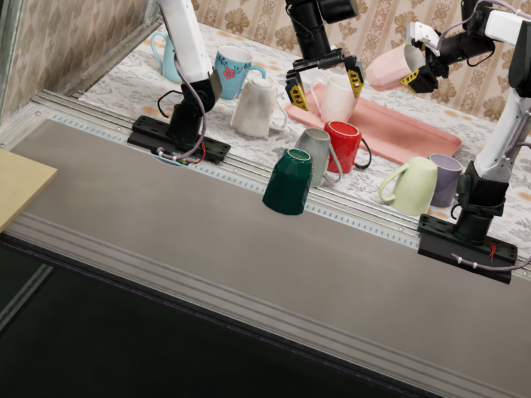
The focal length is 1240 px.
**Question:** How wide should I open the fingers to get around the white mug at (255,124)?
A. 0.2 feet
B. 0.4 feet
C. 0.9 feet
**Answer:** B. 0.4 feet

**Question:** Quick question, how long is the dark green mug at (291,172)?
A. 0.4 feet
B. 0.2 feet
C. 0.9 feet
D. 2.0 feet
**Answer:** A. 0.4 feet

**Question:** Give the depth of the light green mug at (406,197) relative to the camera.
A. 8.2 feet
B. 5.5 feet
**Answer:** A. 8.2 feet

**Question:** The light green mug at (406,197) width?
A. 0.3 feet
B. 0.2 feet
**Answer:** A. 0.3 feet

